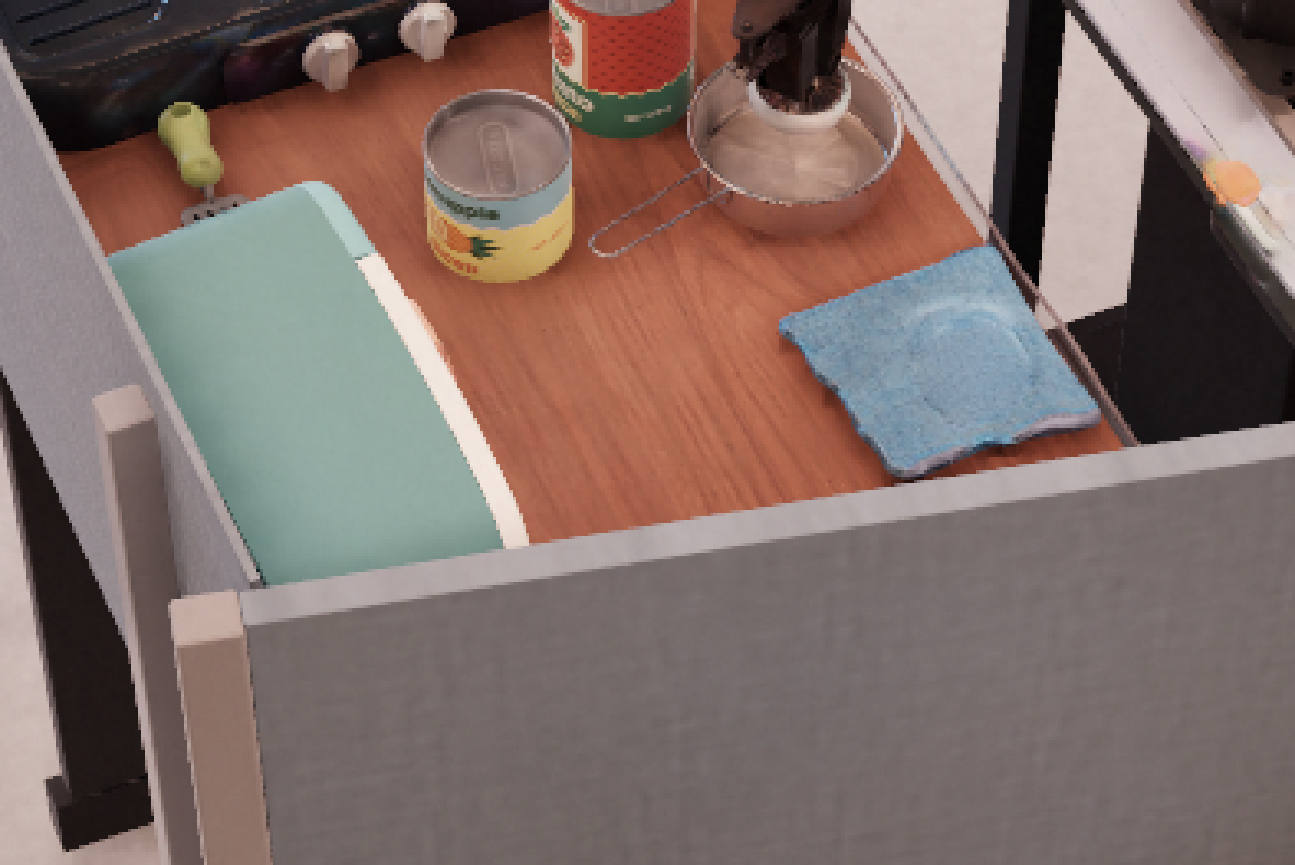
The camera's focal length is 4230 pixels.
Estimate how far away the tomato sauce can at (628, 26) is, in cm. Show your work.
Actual size: about 6.3 cm
Endpoints: (552, 26), (693, 26)
Size in the image = 693 - 552 = 141 px
Depth = focal length * actual size / size in the image = 4230 * 6.3 / 141 = 189.0 cm
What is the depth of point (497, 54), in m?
1.97
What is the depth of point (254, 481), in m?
1.60
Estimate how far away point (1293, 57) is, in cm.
193.5
